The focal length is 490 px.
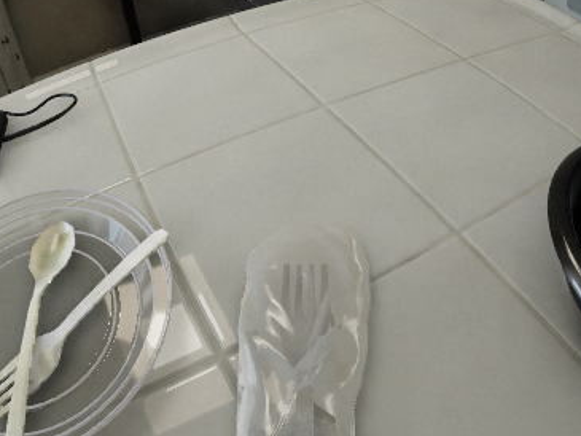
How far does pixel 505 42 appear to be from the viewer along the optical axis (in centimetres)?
44.3

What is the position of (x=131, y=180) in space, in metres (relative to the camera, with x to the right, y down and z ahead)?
(-0.111, -0.026, 0.333)

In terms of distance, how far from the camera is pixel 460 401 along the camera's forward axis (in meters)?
0.212

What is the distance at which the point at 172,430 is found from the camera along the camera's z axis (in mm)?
213

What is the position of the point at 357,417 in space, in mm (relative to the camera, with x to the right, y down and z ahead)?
(30, 92, 213)

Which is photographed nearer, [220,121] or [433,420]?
[433,420]

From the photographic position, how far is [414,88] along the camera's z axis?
0.388 metres

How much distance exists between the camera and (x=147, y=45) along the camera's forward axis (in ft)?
1.515

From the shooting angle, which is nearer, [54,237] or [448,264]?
[448,264]

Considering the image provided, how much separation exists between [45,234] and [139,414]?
0.454 ft

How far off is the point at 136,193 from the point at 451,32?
1.128 ft

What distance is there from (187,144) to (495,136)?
0.229 m

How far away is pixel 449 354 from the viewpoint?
0.230m

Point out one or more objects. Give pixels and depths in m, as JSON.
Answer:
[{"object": "plastic spoon", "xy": [43, 250], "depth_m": 0.284}]

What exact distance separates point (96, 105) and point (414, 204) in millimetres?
282

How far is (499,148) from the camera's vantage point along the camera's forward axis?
1.089 feet

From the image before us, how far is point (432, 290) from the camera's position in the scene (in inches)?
10.11
